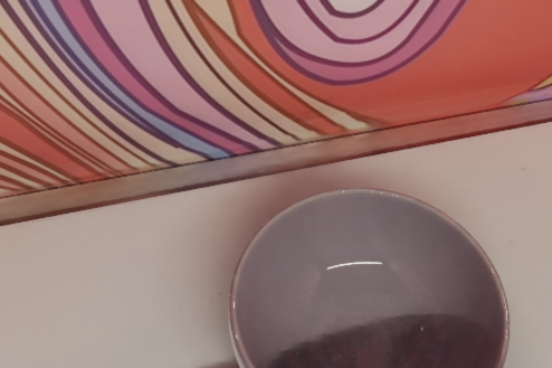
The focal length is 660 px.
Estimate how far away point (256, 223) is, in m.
0.452
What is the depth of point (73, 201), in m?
0.461
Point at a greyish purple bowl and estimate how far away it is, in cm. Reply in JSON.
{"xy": [342, 293], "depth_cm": 42.3}
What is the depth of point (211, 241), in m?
0.441
